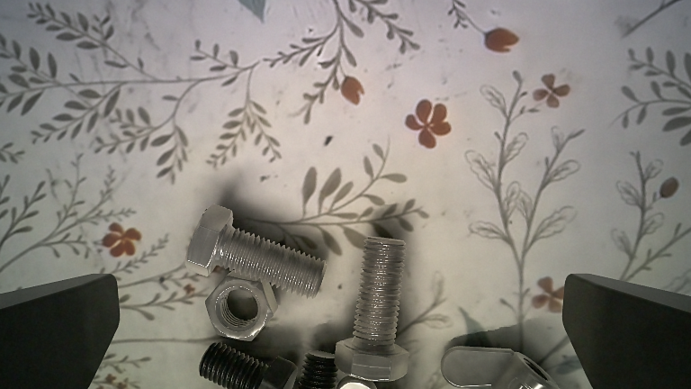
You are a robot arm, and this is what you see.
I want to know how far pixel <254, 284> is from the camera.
205 millimeters
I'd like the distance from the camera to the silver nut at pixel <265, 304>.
205 millimeters
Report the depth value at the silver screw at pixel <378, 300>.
197 millimeters
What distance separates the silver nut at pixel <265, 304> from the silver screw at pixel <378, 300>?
42 millimeters
